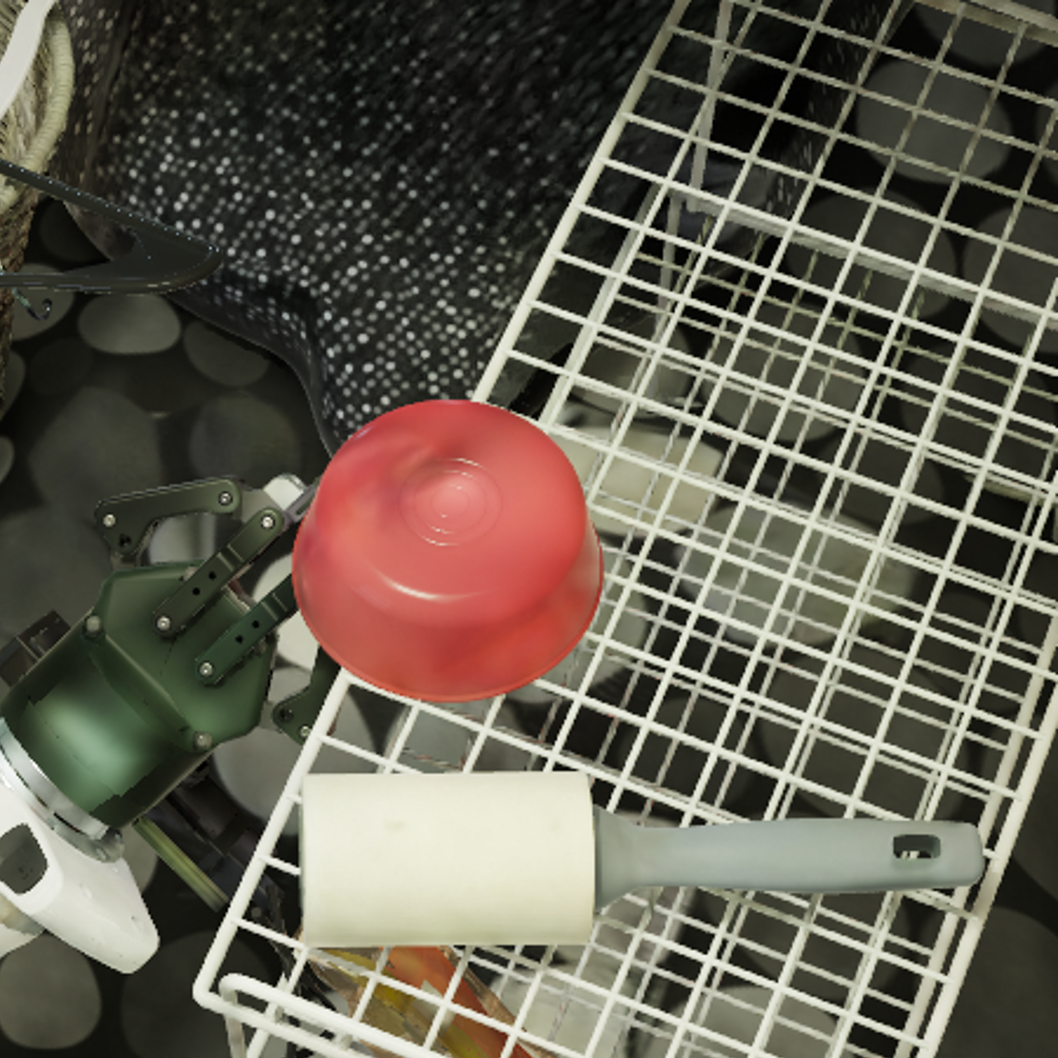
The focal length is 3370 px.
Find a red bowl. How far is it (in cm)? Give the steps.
Pixel: (398, 520)
Edges: (296, 602), (587, 506)
Size in pixels = √((587 − 296)² + (602 − 506)²) = 306 px
Actual size ≈ 11.6 cm
Distance = focal length × actual size ÷ size in pixels = 3370 × 11.6 ÷ 306 = 127.8 cm
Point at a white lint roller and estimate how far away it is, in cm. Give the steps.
Pixel: (518, 828)
Edges: (299, 860), (982, 853)
Size in pixels = √((982 − 299)² + (860 − 853)²) = 683 px
Actual size ≈ 24.1 cm
Distance = focal length × actual size ÷ size in pixels = 3370 × 24.1 ÷ 683 = 118.9 cm
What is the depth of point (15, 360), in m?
1.746
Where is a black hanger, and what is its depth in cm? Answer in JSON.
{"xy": [189, 259], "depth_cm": 136.6}
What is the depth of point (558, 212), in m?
1.677
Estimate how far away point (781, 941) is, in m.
1.580
